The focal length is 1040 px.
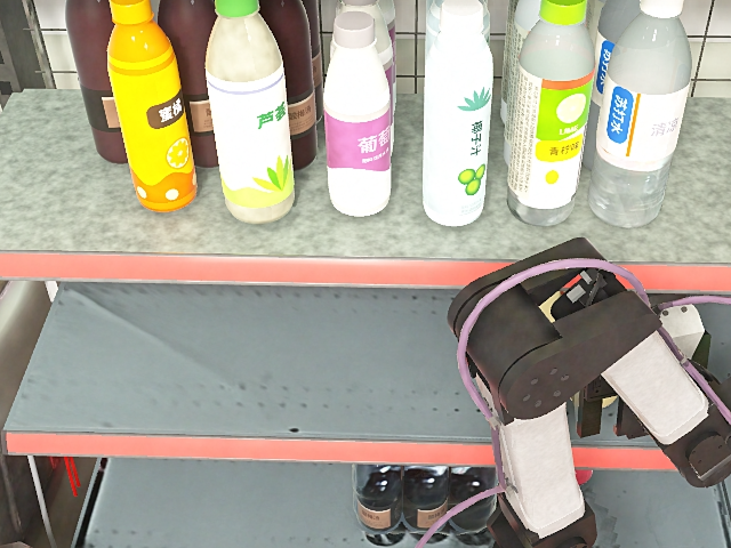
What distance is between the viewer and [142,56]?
2.969 ft

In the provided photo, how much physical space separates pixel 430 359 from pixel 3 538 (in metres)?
0.704

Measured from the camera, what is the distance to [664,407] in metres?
0.839

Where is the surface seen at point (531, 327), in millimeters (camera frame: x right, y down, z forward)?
(115, 37, 717)

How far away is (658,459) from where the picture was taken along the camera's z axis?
1138 millimetres

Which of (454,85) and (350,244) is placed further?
(350,244)

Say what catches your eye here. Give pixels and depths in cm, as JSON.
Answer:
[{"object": "coconut drink", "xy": [462, 120], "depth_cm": 90.8}, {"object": "yellow drink bottle", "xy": [166, 145], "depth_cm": 96.6}, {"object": "aloe drink", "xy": [249, 146], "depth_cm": 93.7}, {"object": "purple-labelled drink bottle", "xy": [355, 97], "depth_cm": 91.6}, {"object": "clear drink bottle", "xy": [560, 126], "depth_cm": 90.8}]

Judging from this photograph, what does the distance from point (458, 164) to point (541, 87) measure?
10.6 cm

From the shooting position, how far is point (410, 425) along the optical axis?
117.2 cm

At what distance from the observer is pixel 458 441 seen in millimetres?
1153

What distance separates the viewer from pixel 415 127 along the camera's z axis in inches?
44.21

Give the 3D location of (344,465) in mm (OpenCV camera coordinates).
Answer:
(-31, 278, 1507)

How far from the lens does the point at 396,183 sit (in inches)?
41.41

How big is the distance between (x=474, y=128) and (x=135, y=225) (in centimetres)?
34.4

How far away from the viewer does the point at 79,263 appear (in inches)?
38.70

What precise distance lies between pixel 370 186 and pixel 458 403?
330 mm

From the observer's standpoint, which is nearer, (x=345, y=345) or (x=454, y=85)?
(x=454, y=85)

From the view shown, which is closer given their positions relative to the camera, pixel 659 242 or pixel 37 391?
pixel 659 242
